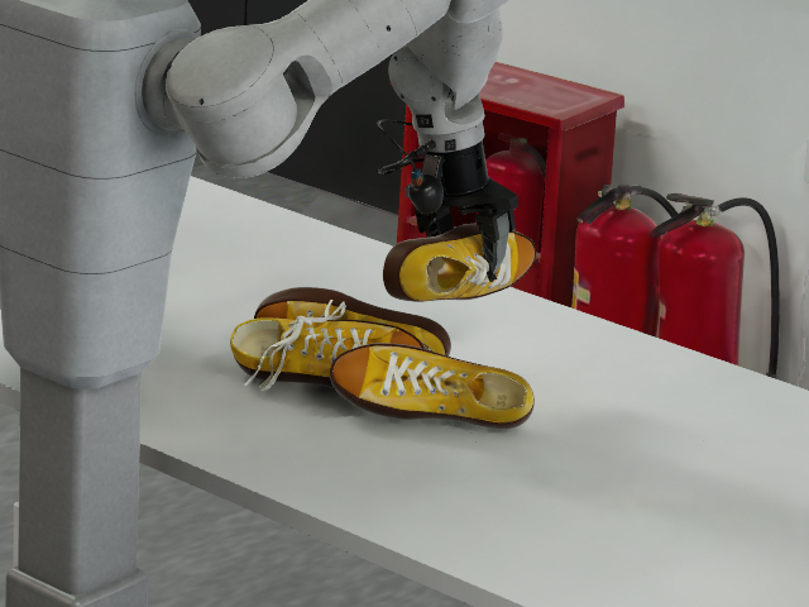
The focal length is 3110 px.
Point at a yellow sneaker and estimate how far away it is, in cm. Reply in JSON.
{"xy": [502, 401], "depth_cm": 357.1}
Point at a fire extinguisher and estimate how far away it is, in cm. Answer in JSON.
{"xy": [700, 302], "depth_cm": 526.9}
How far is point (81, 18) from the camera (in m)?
3.128
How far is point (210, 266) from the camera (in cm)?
402.8
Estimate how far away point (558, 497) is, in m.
3.407
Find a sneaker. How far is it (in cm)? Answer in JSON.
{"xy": [436, 259], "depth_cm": 356.8}
